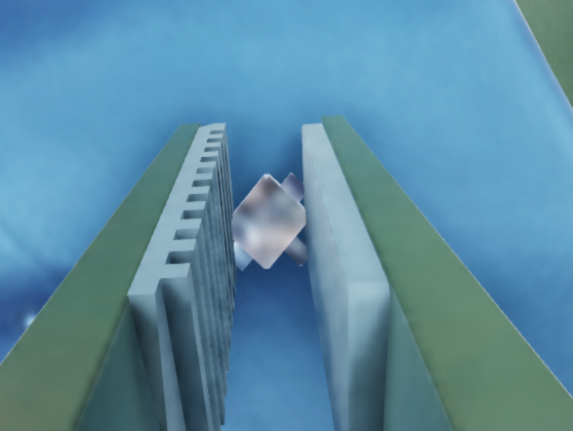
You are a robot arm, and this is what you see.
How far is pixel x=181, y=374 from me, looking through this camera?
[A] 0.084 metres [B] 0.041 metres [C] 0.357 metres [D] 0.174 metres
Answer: B
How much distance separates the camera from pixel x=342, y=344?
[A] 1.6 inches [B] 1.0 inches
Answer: A
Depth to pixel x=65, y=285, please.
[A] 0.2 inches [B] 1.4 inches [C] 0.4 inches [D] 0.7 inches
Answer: B
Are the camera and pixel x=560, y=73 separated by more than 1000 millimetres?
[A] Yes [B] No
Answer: B
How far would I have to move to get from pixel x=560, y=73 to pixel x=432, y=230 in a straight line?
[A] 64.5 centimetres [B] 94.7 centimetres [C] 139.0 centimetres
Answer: A
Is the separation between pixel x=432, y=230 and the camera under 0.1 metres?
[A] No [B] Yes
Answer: B
